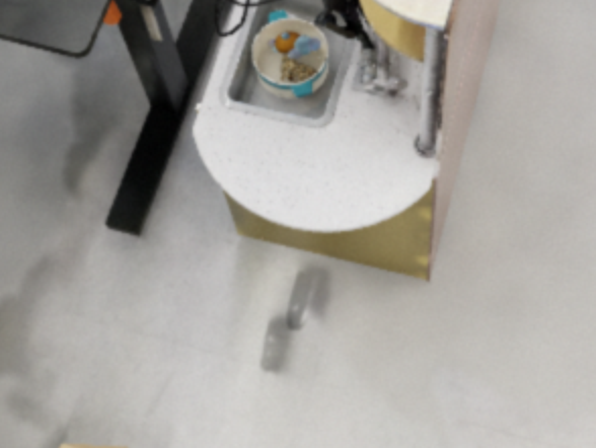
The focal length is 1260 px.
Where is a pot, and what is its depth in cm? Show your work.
Location: (260, 57)
Edges: (274, 95), (305, 20)
Apparent size = √((305 - 274)² + (95 - 20)²) = 81 px
Actual size ≈ 13.4 cm
Depth = focal length × actual size / apparent size = 1260 × 13.4 / 81 = 208.4 cm
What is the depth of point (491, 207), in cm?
254.9
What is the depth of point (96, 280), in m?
2.460
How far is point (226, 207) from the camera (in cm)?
252.8
